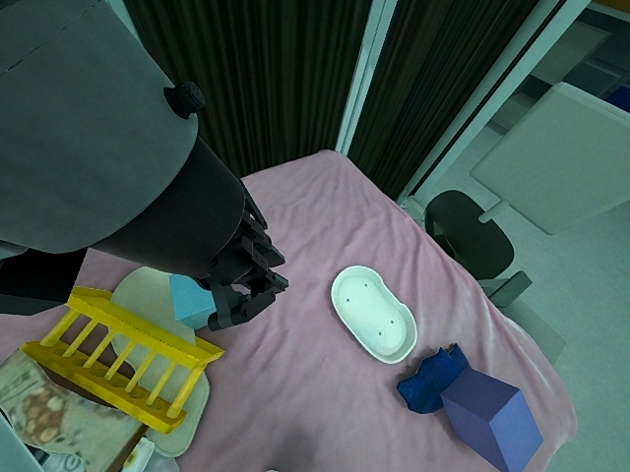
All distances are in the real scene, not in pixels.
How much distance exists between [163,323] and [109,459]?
0.15 metres

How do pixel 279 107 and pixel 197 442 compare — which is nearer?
pixel 197 442

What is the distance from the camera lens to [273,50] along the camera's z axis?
0.58 metres

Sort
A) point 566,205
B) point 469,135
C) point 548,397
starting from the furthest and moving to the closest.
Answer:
point 469,135
point 566,205
point 548,397

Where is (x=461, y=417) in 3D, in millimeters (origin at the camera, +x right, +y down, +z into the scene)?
(198, 246, 285)

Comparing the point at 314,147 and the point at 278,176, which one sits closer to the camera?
the point at 278,176

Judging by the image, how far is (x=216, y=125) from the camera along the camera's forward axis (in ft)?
2.46

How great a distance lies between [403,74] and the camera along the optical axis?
684mm

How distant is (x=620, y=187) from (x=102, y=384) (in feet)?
4.04

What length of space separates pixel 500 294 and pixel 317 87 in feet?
2.60

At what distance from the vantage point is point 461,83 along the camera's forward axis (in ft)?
2.75

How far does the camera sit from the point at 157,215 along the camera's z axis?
0.282 feet

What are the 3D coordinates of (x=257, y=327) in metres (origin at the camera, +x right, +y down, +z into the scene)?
(-0.095, 0.153, 0.349)

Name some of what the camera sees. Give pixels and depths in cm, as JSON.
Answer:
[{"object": "purple cube", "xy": [510, 422], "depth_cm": 25.6}, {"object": "yellow toy rack", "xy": [79, 303], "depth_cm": 25.5}, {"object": "white oval dish", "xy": [388, 321], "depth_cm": 37.8}]

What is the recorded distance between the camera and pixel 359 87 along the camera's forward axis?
0.66 metres

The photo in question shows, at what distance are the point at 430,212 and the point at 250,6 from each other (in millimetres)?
889

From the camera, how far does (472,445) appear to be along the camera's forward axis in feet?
0.94

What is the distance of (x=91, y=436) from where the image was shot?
23.1 cm
